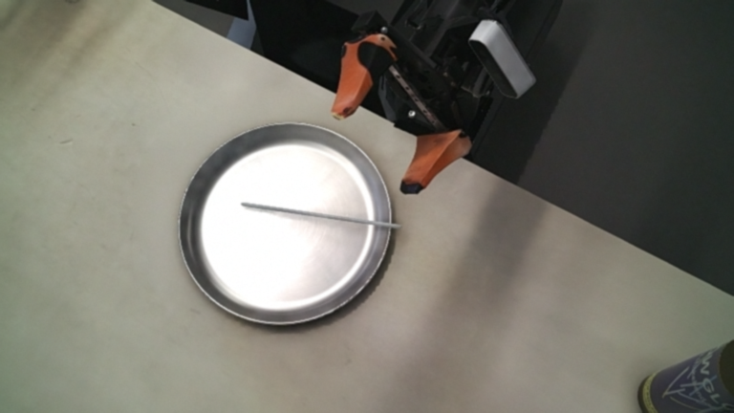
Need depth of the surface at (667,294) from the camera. 0.887 meters
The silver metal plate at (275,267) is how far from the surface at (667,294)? 0.466 meters
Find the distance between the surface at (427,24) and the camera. 0.686 meters
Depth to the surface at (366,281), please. 0.882 meters
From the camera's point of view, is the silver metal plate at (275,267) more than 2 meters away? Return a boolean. false
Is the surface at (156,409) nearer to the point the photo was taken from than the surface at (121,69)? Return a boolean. true
